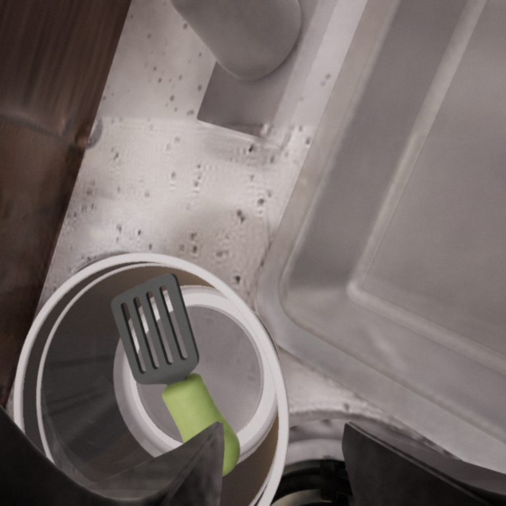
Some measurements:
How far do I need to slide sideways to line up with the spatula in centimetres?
3.5 centimeters to the left
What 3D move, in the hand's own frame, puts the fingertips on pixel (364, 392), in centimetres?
3.4 centimeters to the right, 1.1 centimeters down, 2.7 centimeters forward
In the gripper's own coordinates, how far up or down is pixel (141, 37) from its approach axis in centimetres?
12.4 centimeters up
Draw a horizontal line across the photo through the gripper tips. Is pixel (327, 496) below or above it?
below
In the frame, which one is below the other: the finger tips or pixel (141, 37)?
the finger tips
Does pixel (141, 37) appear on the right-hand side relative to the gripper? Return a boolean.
false
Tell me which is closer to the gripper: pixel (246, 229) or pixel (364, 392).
pixel (364, 392)
